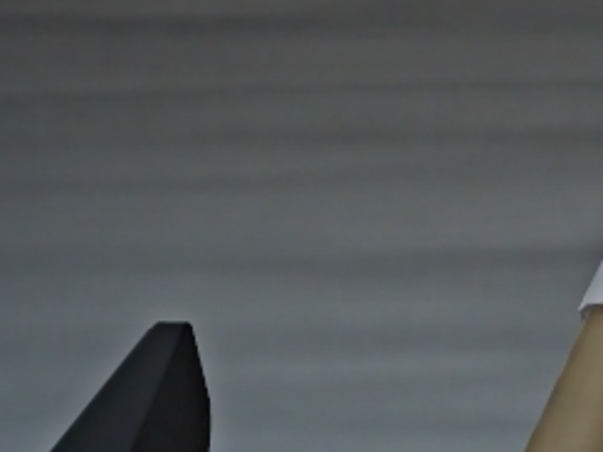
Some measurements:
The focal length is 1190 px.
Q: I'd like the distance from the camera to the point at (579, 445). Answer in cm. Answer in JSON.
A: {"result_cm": 22.5}
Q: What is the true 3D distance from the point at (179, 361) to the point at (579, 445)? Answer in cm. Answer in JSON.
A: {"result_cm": 14.4}
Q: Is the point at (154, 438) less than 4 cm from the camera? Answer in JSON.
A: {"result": false}
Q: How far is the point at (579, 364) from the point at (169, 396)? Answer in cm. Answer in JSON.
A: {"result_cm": 15.3}
